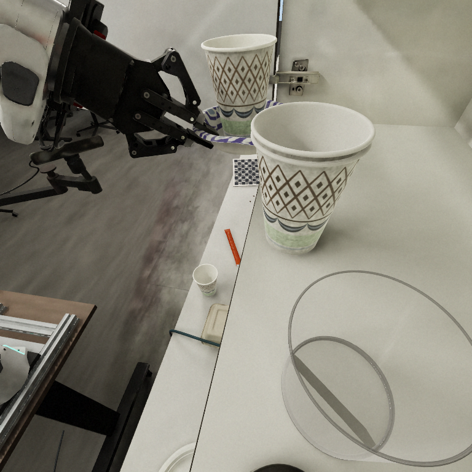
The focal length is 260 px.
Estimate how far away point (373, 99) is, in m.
0.434
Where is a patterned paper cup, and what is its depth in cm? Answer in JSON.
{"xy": [247, 52], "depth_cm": 27.7}
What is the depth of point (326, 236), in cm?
27.5
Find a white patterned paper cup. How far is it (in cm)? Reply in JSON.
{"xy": [289, 192], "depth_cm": 19.4}
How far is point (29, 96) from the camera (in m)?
0.207
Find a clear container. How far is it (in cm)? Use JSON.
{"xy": [370, 326], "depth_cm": 17.1}
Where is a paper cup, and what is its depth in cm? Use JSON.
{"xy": [350, 129], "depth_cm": 20.8}
